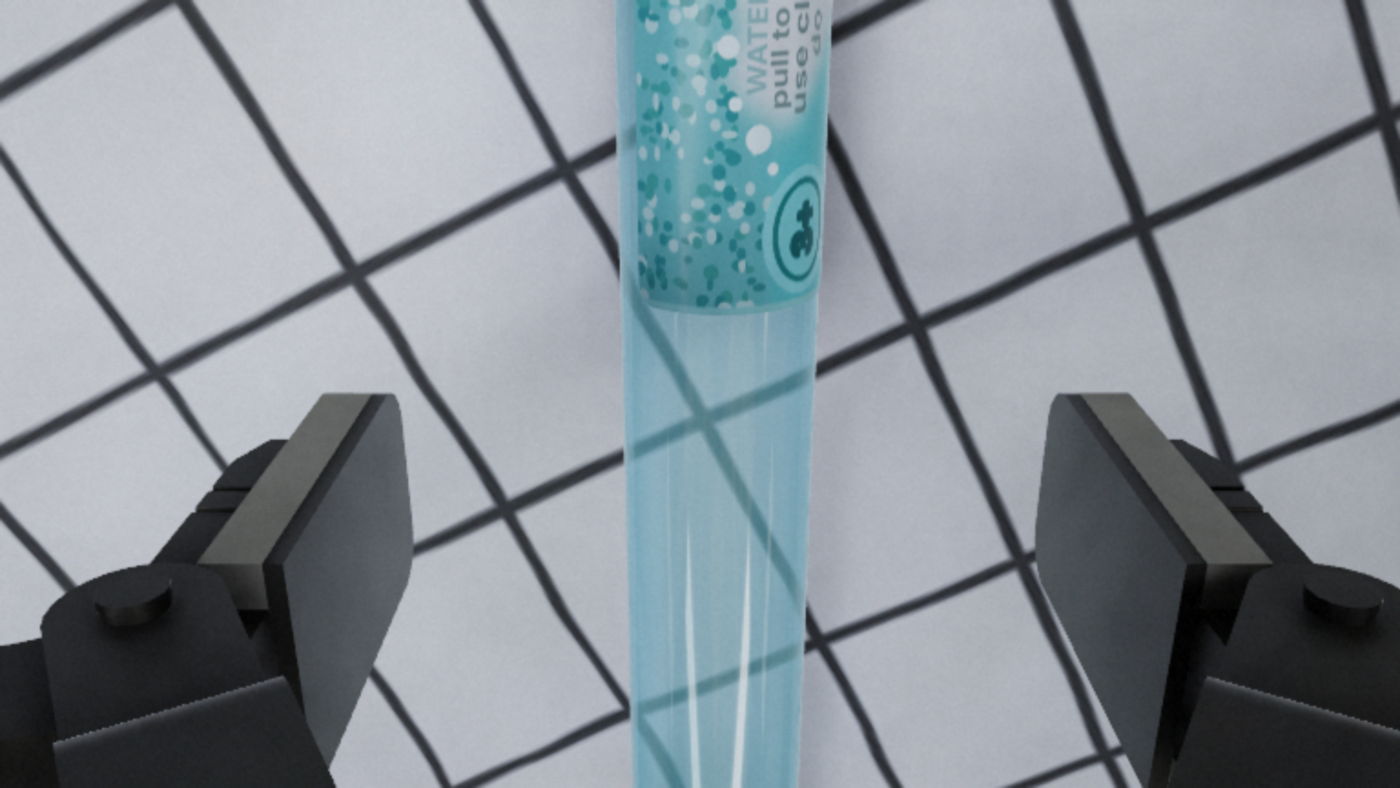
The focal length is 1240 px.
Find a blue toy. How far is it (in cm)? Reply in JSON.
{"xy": [742, 265], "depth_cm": 16.4}
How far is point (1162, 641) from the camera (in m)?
0.099
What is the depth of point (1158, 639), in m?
0.100
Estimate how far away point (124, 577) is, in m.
0.088
